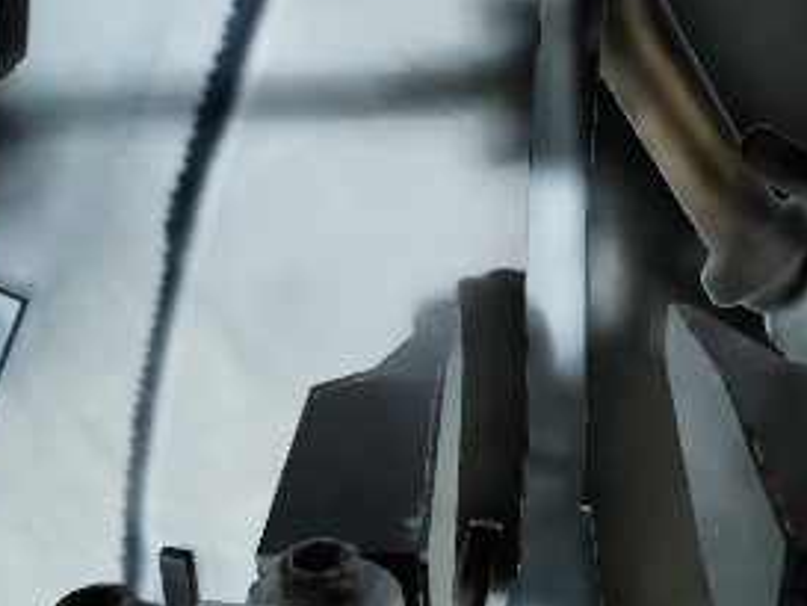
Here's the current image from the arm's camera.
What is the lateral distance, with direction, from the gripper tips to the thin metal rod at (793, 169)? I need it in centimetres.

right 2.9 cm

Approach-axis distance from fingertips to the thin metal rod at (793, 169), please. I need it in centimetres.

1.5 cm

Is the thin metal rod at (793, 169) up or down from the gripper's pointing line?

up

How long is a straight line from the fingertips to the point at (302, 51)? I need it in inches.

2.3 in

